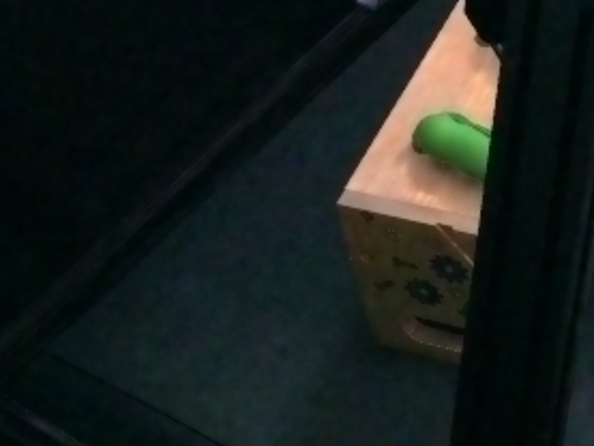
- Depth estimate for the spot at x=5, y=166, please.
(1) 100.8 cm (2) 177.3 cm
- (1) 100.8 cm
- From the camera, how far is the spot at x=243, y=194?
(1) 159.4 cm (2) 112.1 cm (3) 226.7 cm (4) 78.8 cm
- (2) 112.1 cm
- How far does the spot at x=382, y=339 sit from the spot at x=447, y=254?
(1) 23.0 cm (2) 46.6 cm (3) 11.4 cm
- (3) 11.4 cm
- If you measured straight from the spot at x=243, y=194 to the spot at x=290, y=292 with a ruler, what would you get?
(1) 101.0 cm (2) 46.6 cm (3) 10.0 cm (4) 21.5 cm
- (3) 10.0 cm
